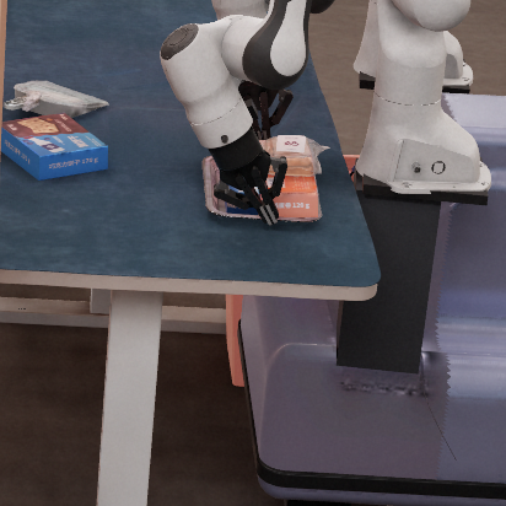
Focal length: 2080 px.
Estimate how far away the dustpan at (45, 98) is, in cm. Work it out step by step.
True size ≈ 15.5 cm
Edge pixels: (14, 93), (100, 107)
Size in pixels = √((100 − 14)² + (107 − 93)²) = 87 px
Distance = focal length × true size ÷ size in pixels = 2080 × 15.5 ÷ 87 = 370.6 cm
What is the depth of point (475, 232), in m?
3.680
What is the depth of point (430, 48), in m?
3.382
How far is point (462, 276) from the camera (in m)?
3.714
